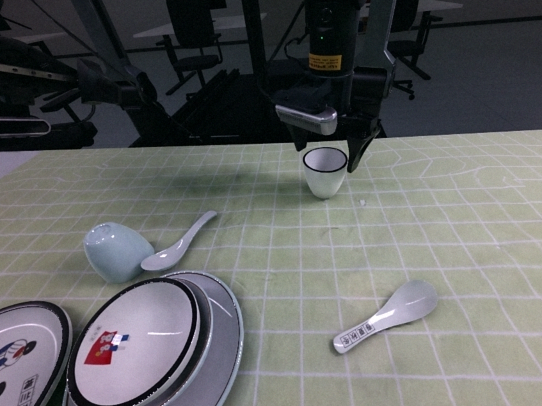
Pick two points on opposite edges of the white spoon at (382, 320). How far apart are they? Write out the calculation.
Physical size ≈ 13.2 cm
Endpoints: (337, 351), (433, 287)
Size in the image = √((433 − 337)² + (351 − 287)²) = 115 px
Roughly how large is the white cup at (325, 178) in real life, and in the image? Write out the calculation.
Physical size ≈ 9.3 cm
Endpoints: (325, 147), (325, 198)
Size in the image = 198 − 147 = 51 px
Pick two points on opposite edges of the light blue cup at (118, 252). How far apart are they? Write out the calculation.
Physical size ≈ 9.0 cm
Endpoints: (93, 228), (140, 274)
Size in the image = √((140 − 93)² + (274 − 228)²) = 66 px
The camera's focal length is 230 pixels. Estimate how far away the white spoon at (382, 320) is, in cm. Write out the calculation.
Depth = focal length × physical size / size in the image = 230 × 13.2 / 115 = 26.4 cm
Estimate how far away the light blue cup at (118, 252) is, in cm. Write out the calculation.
Depth = focal length × physical size / size in the image = 230 × 9.0 / 66 = 31.4 cm
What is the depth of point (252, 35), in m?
0.52
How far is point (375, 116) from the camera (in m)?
0.30
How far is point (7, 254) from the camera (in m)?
0.39
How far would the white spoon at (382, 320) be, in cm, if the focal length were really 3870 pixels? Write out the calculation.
Depth = focal length × physical size / size in the image = 3870 × 13.2 / 115 = 444.2 cm
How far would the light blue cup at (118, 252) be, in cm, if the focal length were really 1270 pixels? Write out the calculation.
Depth = focal length × physical size / size in the image = 1270 × 9.0 / 66 = 173.2 cm
